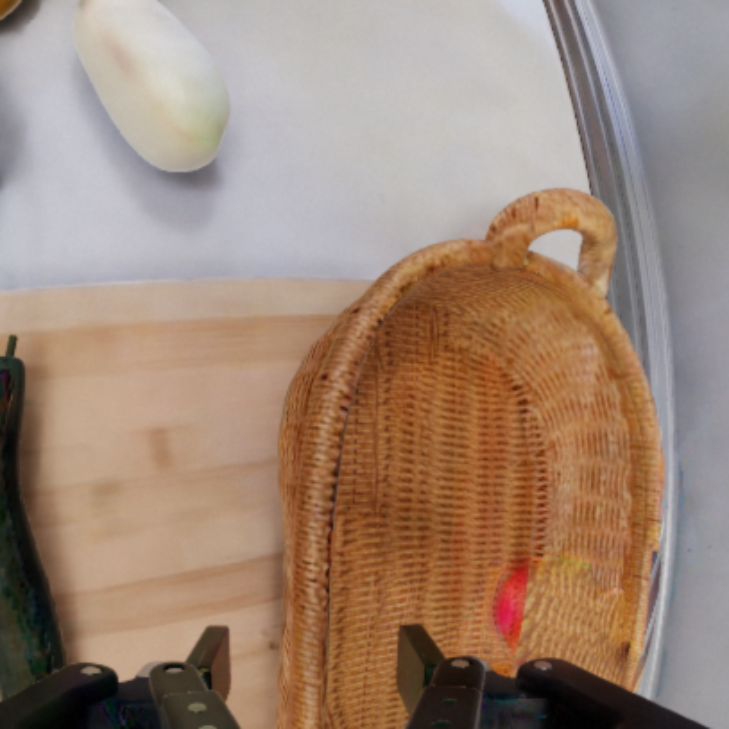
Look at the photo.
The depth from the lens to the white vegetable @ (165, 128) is 23 cm.
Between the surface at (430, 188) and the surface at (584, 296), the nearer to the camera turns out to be the surface at (584, 296).
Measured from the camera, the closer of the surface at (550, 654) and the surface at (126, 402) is the surface at (126, 402).
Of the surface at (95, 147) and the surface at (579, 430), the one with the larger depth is the surface at (579, 430).
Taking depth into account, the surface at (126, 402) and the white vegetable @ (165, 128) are 13 cm apart.
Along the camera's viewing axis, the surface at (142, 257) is 27 cm out.
